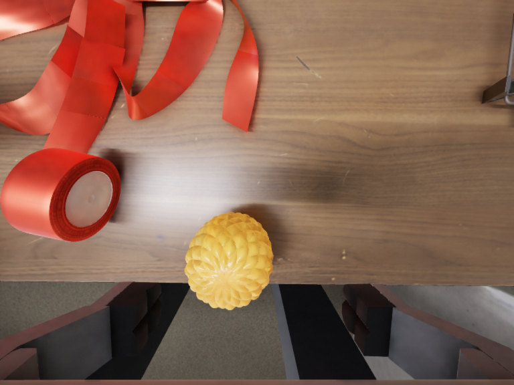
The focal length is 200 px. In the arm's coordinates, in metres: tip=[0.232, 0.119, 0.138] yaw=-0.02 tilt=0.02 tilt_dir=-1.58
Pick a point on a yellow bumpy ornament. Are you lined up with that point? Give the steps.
Yellow bumpy ornament: pixel (225, 242)
Where the gripper would land: (253, 211)
Error right in the picture ~ -0.023 m
Error up in the picture ~ -0.007 m
Picture right, in the arm's axes = (cos(yaw), sin(yaw)) = (cos(-0.02), sin(-0.02)) = (1.000, -0.020)
Picture up, in the arm's axes = (-sin(yaw), cos(yaw)) = (0.020, 1.000)
Move = error right * picture right + error up * picture up = -0.023 * (1.000, -0.020) + (-0.007) * (0.020, 1.000) = (-0.023, -0.007) m
New position = tip + move = (0.232, 0.119) + (-0.023, -0.007) = (0.209, 0.112) m
Distance to move = sqrt((-0.023)**2 + (-0.007)**2) = 0.024 m
Lined up (within 0.02 m)? 0.024 >= 0.02, so no
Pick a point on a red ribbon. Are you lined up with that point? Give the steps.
Red ribbon: pixel (110, 29)
Where the gripper would land: (253, 211)
Error right in the picture ~ -0.146 m
Error up in the picture ~ 0.188 m
Picture right, in the arm's axes = (cos(yaw), sin(yaw)) = (cos(-0.02), sin(-0.02)) = (1.000, -0.020)
Picture up, in the arm's axes = (-sin(yaw), cos(yaw)) = (0.020, 1.000)
Move = error right * picture right + error up * picture up = -0.146 * (1.000, -0.020) + 0.188 * (0.020, 1.000) = (-0.142, 0.191) m
New position = tip + move = (0.232, 0.119) + (-0.142, 0.191) = (0.090, 0.310) m
Distance to move = sqrt((-0.142)**2 + 0.191**2) = 0.238 m
Lined up (within 0.02 m)? 0.238 >= 0.02, so no
